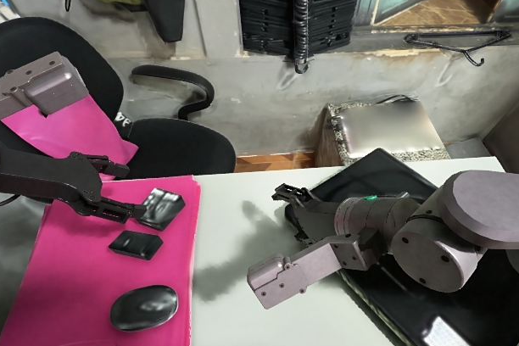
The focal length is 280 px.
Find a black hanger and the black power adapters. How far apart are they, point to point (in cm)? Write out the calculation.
Black hanger: at (510, 33), depth ≈ 110.7 cm
Black power adapters: at (158, 204), depth ≈ 49.1 cm
Difference in the image plane ≈ 128.4 cm
Depth difference = 110.7 - 49.1 = 61.6 cm
Straight-line distance = √(difference in the image plane² + depth difference²) = √(128.4² + 61.6²) = 142.4 cm
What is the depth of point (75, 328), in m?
0.41
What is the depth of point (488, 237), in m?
0.17
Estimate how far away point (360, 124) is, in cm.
114.1
